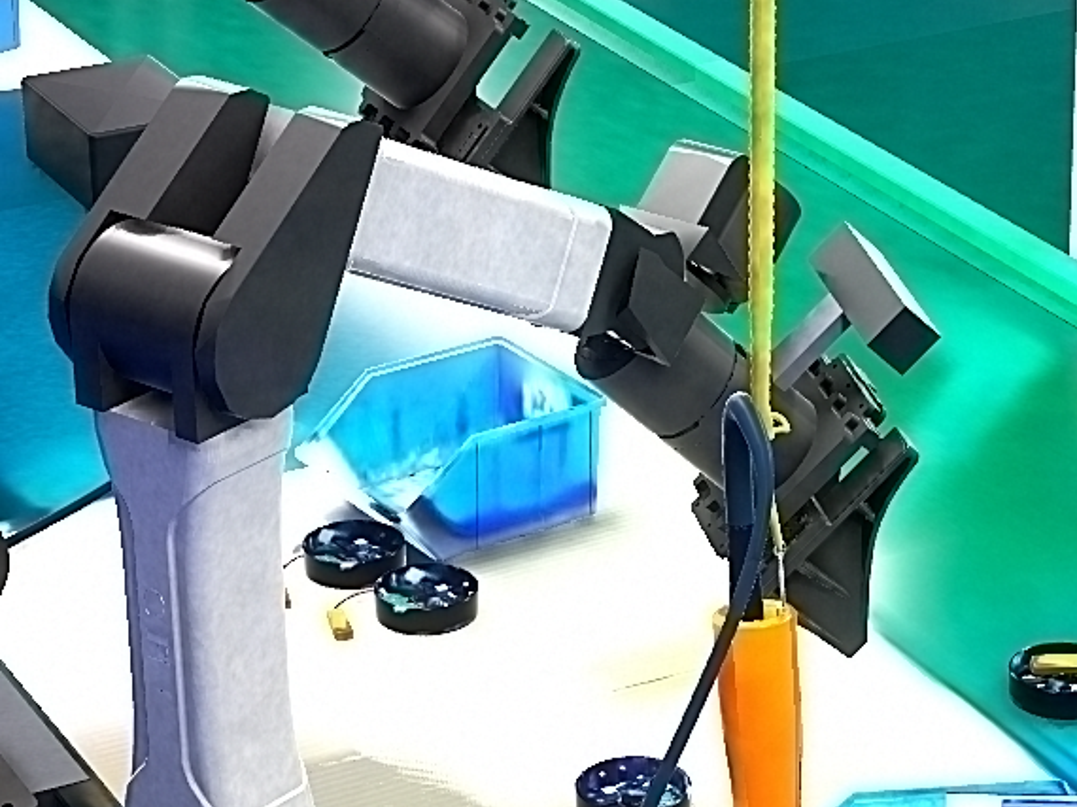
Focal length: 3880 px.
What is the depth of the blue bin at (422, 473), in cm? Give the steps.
Actual size ≈ 15.6 cm
Edge pixels: (330, 484), (600, 411)
Size in the image = √((600 - 330)² + (484 - 411)²) = 280 px
Depth = focal length × actual size / size in the image = 3880 × 15.6 / 280 = 216.2 cm
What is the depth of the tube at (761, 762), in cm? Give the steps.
Actual size ≈ 3.1 cm
Edge pixels: (727, 765), (802, 760)
Size in the image = √((802 - 727)² + (765 - 760)²) = 75 px
Depth = focal length × actual size / size in the image = 3880 × 3.1 / 75 = 160.4 cm
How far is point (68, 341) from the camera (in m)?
1.508
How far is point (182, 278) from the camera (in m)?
1.471
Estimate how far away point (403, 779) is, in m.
1.930
